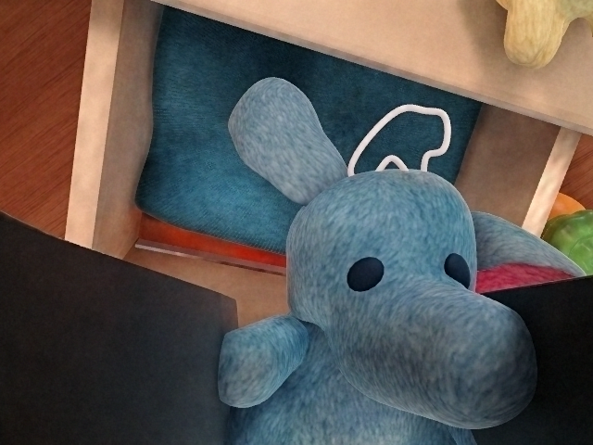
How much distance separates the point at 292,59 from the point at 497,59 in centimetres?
6.4

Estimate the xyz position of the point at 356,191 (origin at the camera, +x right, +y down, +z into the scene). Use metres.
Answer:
(0.010, -0.005, 0.076)

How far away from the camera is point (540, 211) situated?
115 mm

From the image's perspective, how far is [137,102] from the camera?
0.401 feet

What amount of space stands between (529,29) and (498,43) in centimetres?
1.8

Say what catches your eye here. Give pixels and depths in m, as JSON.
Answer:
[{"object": "blue stuffed animal", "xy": [367, 379], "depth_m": 0.067}]

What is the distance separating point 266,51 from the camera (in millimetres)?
133

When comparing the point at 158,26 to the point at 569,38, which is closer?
the point at 569,38

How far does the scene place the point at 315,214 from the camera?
0.077 m

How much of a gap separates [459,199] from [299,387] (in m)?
0.041

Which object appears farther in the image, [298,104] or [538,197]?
[538,197]

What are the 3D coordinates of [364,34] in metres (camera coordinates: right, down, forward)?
(0.012, -0.033, 0.083)

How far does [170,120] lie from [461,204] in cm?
9.7

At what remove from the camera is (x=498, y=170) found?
5.16 inches

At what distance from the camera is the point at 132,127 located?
123mm

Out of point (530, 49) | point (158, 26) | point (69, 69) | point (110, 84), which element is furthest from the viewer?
point (69, 69)

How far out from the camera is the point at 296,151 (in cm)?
8.3

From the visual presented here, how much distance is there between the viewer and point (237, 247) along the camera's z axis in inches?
6.49
